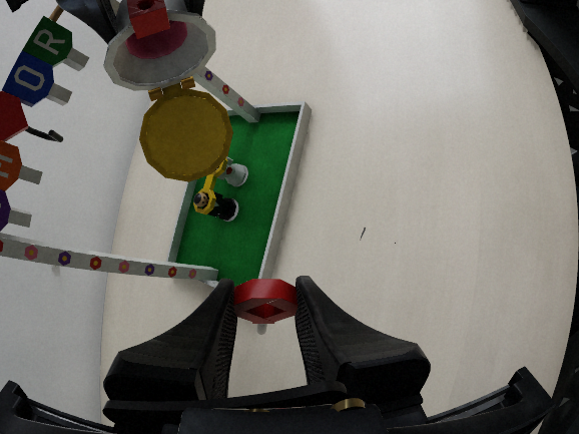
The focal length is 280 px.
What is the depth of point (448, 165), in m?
0.233
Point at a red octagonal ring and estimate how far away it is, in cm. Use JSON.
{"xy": [270, 301], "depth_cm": 10.9}
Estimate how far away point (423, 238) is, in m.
0.234
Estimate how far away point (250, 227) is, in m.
0.332
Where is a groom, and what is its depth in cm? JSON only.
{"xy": [227, 207], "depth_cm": 34.8}
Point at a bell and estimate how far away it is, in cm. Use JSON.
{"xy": [197, 127], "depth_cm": 20.3}
